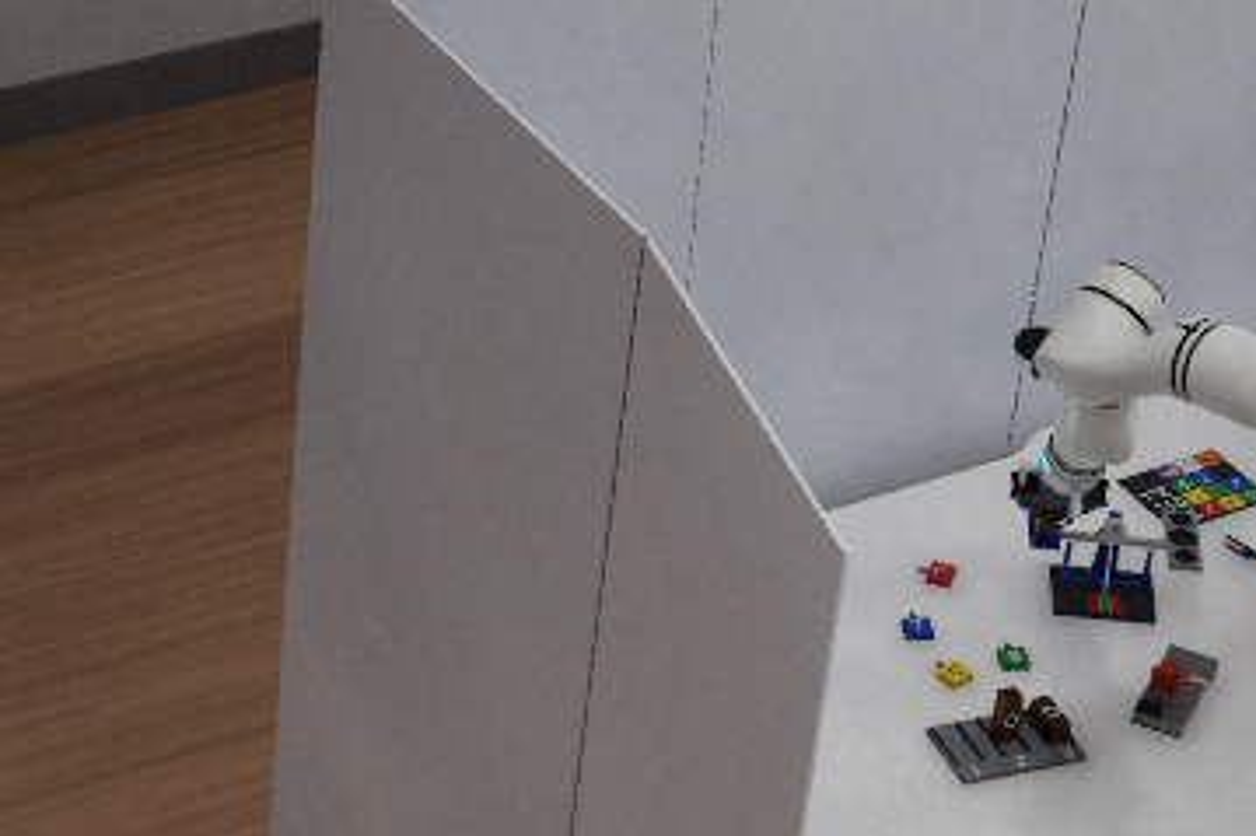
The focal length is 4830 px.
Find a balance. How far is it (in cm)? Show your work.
Location: (1068, 592)
Endpoints: (1116, 510), (1116, 621)
Size in pixels = 621 - 510 = 111 px
Real size ≈ 10.2 cm
Depth = focal length * real size / size in pixels = 4830 * 10.2 / 111 = 443.8 cm
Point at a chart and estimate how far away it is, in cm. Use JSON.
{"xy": [1215, 480], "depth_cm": 466.3}
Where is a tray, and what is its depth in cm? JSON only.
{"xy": [1023, 757], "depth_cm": 428.6}
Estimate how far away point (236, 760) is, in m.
5.312
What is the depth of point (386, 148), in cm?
384.7
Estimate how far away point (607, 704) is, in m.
3.798
